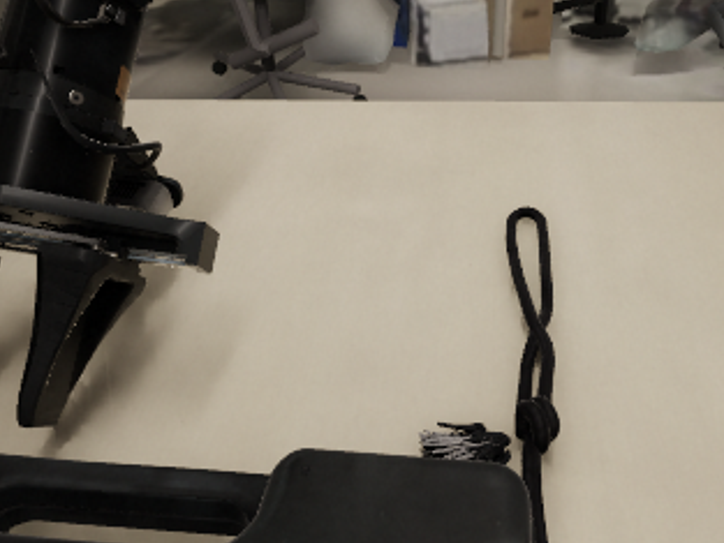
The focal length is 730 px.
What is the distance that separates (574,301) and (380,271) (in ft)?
0.37

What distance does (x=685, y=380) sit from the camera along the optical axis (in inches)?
13.22

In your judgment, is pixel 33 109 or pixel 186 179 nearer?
pixel 33 109

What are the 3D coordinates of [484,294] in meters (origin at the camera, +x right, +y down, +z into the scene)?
(0.068, 0.013, 0.403)

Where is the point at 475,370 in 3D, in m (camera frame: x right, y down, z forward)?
(0.055, 0.048, 0.352)

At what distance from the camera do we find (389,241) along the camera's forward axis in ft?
1.50

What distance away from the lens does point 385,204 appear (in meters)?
0.50

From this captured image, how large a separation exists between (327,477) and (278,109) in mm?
478

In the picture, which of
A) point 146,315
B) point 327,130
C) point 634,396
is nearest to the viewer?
point 634,396

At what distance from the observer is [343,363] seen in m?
0.36

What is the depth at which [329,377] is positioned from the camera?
1.165 ft

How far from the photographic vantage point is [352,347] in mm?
373

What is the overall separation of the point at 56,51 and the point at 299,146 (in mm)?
279

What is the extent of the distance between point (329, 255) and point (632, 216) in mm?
199

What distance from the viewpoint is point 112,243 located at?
31.8 cm

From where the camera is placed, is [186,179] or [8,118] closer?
[8,118]

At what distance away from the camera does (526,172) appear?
1.727 feet
